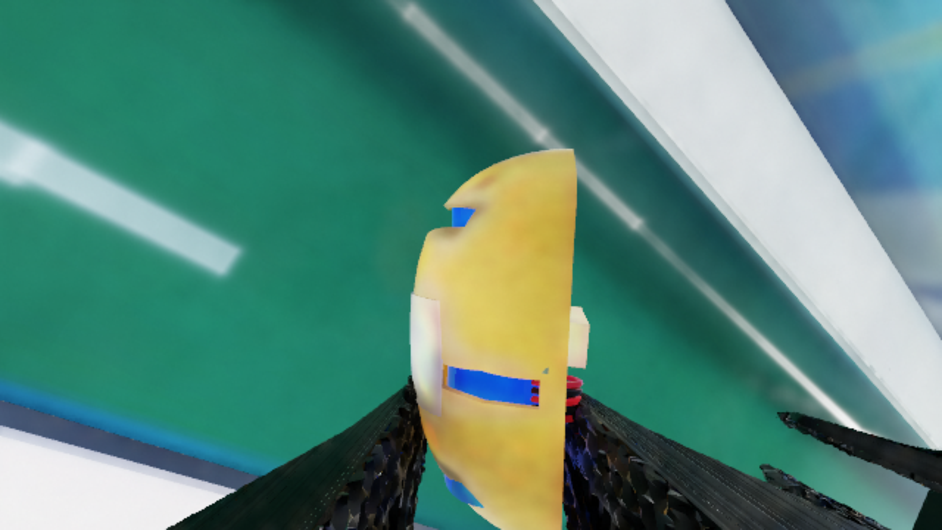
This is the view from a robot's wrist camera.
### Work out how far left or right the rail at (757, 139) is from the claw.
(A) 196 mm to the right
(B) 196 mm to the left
(A)

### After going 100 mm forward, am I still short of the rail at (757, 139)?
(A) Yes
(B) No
(A)

